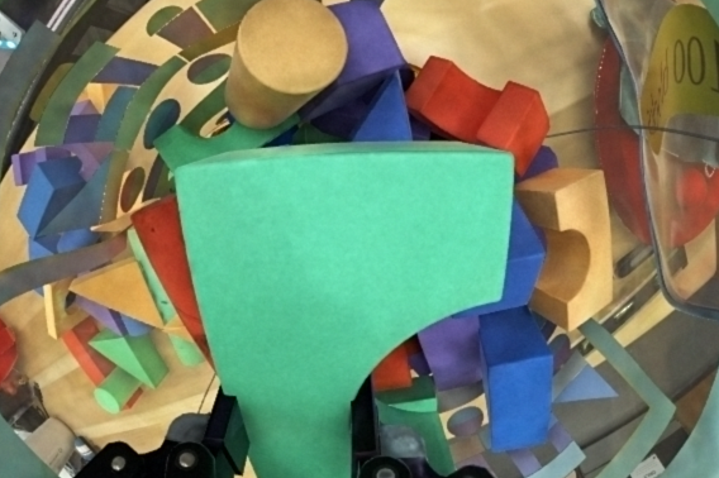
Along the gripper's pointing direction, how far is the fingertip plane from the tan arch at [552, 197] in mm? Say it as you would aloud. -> Forty-nine millimetres.
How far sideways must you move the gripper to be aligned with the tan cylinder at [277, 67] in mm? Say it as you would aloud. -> Left: seven millimetres.
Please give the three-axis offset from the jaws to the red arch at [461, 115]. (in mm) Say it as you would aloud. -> Right: eighty-one millimetres, up: sixty-seven millimetres, forward: one hundred seventeen millimetres.
